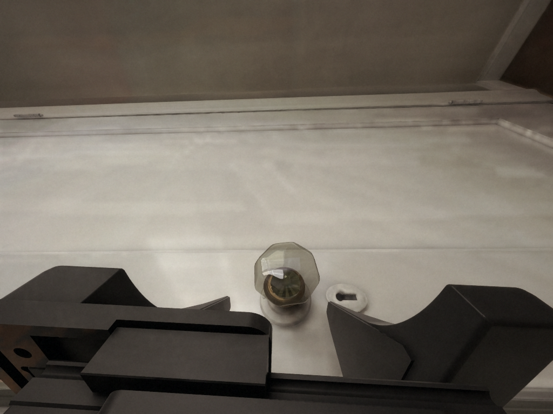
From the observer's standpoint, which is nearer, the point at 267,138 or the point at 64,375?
the point at 64,375

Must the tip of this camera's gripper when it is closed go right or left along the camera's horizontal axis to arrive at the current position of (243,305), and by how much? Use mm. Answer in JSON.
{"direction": "left", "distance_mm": 35}

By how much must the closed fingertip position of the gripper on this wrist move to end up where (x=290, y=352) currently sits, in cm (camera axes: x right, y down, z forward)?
(1.1, 5.0, 1.7)

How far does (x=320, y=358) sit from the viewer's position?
16.4 cm

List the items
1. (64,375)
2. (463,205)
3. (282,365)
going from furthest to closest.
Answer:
(463,205) → (282,365) → (64,375)

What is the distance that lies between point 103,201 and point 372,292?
45.5cm

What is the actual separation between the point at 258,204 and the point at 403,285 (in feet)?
0.747

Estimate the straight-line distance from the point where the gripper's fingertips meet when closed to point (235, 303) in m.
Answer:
0.070

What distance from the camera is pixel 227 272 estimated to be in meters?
0.227

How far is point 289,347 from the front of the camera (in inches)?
6.72

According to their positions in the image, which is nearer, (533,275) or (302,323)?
(302,323)

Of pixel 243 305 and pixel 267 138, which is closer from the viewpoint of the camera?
pixel 243 305

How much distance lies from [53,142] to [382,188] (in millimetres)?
894

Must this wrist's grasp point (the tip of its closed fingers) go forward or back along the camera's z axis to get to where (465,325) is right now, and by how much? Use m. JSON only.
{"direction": "back", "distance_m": 0.106}

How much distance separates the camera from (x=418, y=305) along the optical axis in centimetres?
19.3

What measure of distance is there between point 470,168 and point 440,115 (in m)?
0.301

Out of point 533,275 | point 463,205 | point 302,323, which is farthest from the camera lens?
point 463,205

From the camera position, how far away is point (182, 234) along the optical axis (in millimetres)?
292

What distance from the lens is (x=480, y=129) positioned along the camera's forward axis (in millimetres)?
544

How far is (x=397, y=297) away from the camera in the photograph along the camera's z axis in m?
0.199

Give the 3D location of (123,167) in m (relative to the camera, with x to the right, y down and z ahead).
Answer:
(-0.352, -0.090, 0.454)

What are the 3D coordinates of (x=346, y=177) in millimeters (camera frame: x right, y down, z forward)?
(141, -60, 393)

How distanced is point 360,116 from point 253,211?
0.517 meters

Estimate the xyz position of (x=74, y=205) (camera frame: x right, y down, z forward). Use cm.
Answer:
(-36.4, -0.2, 35.5)

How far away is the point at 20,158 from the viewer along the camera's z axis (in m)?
0.505

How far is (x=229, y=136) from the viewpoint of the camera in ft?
1.869

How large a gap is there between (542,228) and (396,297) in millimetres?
274
